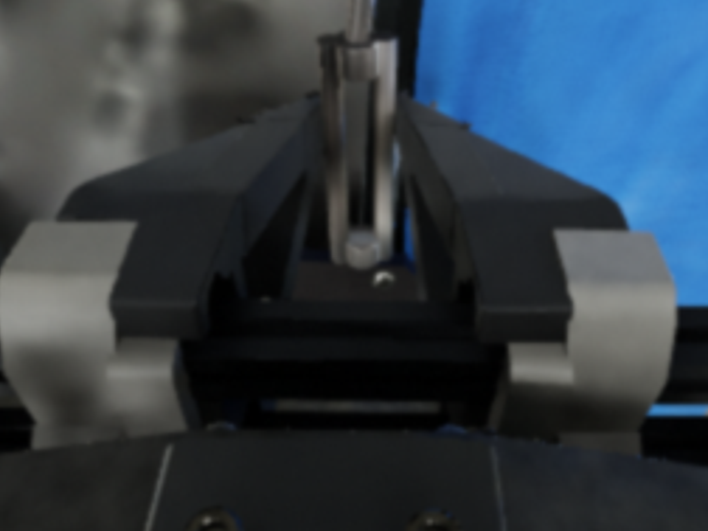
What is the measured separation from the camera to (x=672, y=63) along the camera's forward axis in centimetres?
19.8

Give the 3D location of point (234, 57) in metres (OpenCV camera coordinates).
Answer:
(-0.038, -0.070, 0.207)

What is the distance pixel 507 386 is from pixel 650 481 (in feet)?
0.07

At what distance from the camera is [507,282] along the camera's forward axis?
0.259 ft

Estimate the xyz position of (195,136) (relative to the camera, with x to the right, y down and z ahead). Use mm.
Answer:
(-56, -48, 232)

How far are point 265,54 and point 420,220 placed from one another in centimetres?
10.1

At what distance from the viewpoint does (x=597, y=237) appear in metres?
0.08

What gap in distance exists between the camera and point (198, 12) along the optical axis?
0.20 meters

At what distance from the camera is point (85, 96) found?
0.725 feet

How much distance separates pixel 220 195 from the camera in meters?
0.09

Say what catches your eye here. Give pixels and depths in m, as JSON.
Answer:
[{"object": "turnbuckle", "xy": [377, 63], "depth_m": 0.137}]

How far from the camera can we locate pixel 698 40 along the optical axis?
191mm

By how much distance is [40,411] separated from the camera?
9.0cm

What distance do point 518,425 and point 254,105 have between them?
16.5cm

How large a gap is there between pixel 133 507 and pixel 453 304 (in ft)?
0.16
